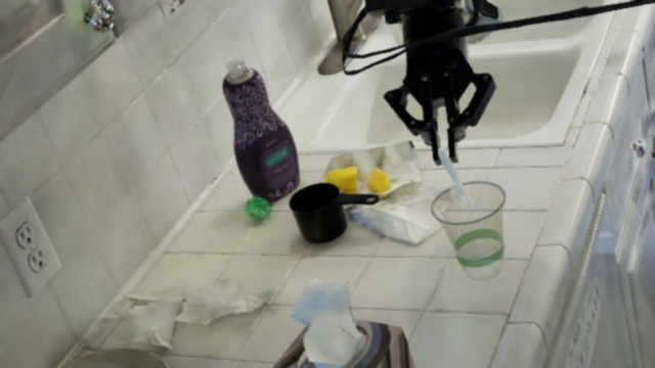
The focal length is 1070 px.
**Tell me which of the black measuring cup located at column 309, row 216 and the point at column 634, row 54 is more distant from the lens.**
The point at column 634, row 54.

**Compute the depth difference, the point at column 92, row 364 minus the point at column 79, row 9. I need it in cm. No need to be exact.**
38 centimeters.

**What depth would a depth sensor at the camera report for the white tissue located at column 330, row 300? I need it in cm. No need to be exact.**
113 centimeters.

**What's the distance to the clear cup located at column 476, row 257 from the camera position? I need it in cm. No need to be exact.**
134 centimeters.

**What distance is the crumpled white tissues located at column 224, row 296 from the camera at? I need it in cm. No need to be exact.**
149 centimeters.

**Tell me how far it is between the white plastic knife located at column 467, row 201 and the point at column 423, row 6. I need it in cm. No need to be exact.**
25 centimeters.

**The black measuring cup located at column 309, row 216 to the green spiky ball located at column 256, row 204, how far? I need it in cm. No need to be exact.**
15 centimeters.

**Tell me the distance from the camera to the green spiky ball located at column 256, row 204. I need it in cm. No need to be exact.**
165 centimeters.

